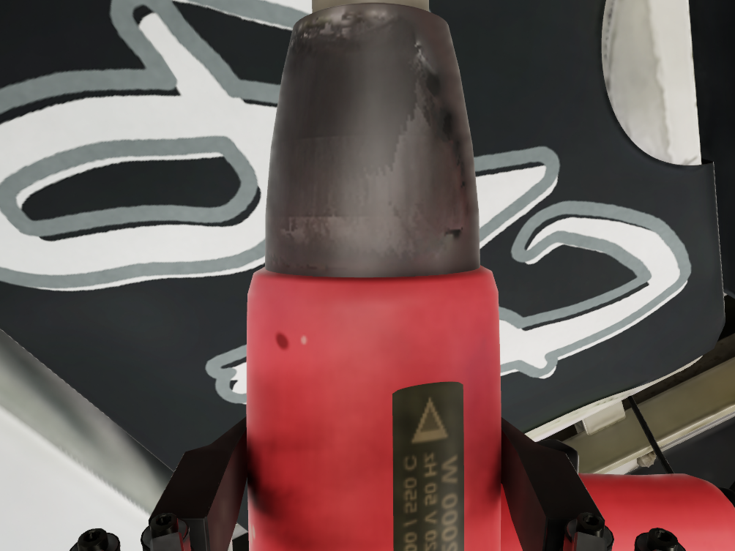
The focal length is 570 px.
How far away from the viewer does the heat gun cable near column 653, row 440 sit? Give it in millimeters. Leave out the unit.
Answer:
441
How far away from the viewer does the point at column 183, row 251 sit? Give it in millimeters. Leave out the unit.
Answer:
313
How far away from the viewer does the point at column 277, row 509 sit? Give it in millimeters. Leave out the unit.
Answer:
144
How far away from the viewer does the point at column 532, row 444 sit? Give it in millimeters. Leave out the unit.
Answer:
154
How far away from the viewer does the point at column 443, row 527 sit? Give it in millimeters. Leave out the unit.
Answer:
139
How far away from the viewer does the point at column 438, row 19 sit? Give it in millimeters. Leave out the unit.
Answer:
145
